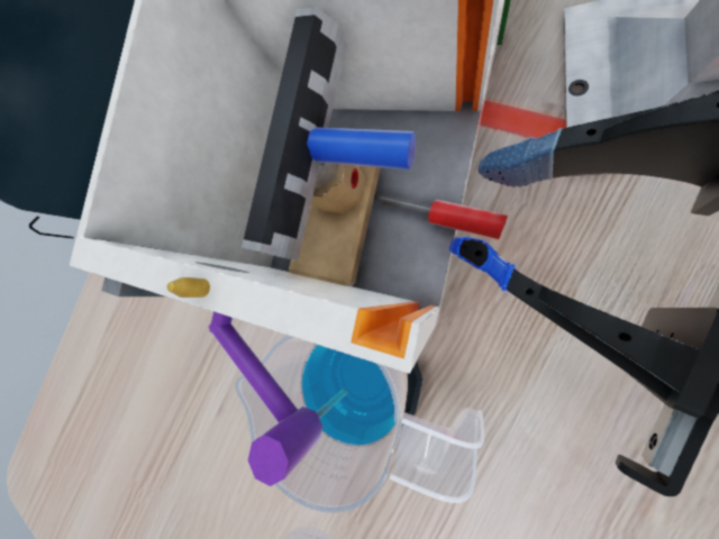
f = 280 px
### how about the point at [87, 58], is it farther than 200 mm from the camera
yes

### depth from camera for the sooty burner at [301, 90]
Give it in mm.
125 mm from the camera.

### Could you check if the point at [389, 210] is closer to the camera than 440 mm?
yes

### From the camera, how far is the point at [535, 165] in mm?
Its depth is about 122 mm.

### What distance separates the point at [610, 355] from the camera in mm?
Around 94 mm.

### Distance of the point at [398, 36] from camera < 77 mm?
no

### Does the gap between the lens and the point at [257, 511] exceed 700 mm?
no

